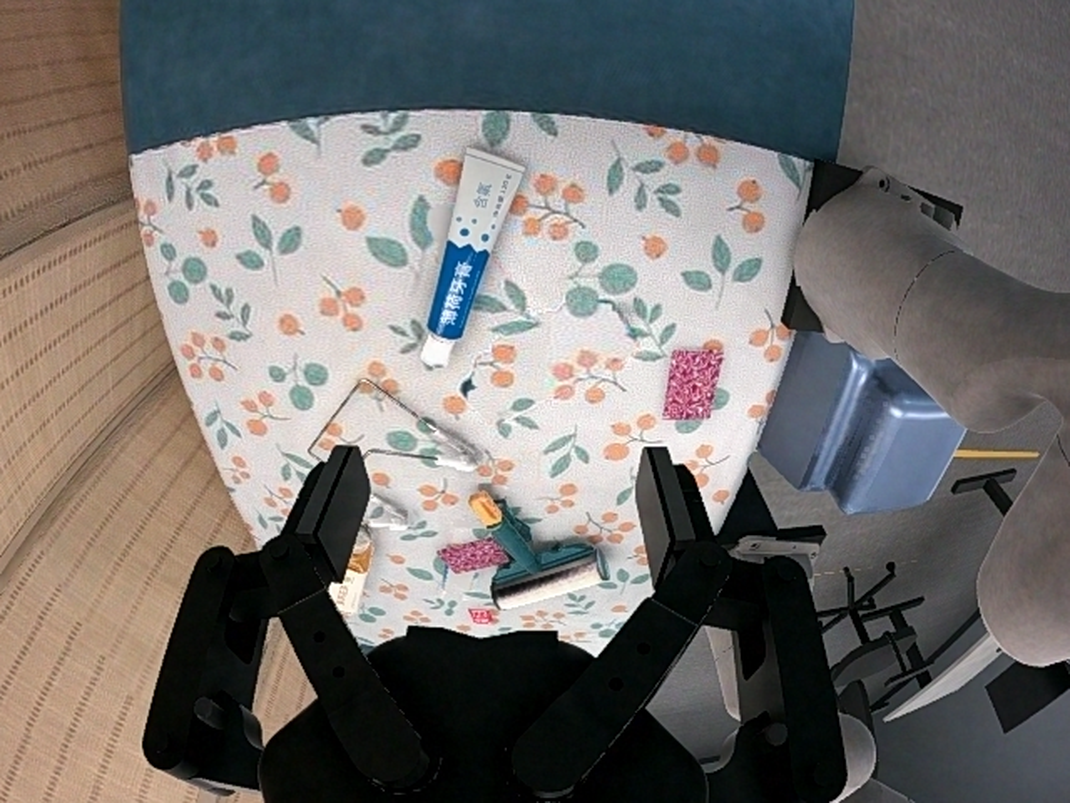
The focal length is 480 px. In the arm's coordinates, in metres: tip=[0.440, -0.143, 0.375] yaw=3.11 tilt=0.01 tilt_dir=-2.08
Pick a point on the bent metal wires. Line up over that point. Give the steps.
Bent metal wires: pixel (468, 454)
Going straight down, the gripper lands at: (520, 226)
Offset right in the picture ≈ -0.059 m
Offset up in the picture ≈ -0.245 m
Picture right, in the arm's axes = (cos(yaw), sin(yaw)) = (cos(3.11), sin(3.11)) = (-1.000, 0.032)
Picture up, in the arm's axes = (-sin(yaw), cos(yaw)) = (-0.032, -1.000)
Move = offset right × picture right + offset up × picture up = -0.059 × (-1.000, 0.032) + (-0.245) × (-0.032, -1.000) = (0.067, 0.243) m
Goal = tip + move = (0.440, -0.143) + (0.067, 0.243) = (0.507, 0.100) m
Distance to move = √(0.067² + 0.243²) = 0.252 m
Lined up before moving (within 0.02 m)? 0.252 ≥ 0.02, so no
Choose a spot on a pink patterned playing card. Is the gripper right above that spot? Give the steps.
Pink patterned playing card: pixel (686, 387)
Going straight down, the gripper lands at: (520, 226)
Offset right in the picture ≈ 0.172 m
Offset up in the picture ≈ -0.163 m
Picture right, in the arm's axes = (cos(yaw), sin(yaw)) = (cos(3.11), sin(3.11)) = (-1.000, 0.032)
Picture up, in the arm's axes = (-sin(yaw), cos(yaw)) = (-0.032, -1.000)
Move = offset right × picture right + offset up × picture up = 0.172 × (-1.000, 0.032) + (-0.163) × (-0.032, -1.000) = (-0.167, 0.169) m
Goal = tip + move = (0.440, -0.143) + (-0.167, 0.169) = (0.273, 0.026) m
Distance to move = √((-0.167)² + 0.169²) = 0.238 m
Lined up (within 0.02 m)? 0.238 ≥ 0.02, so no
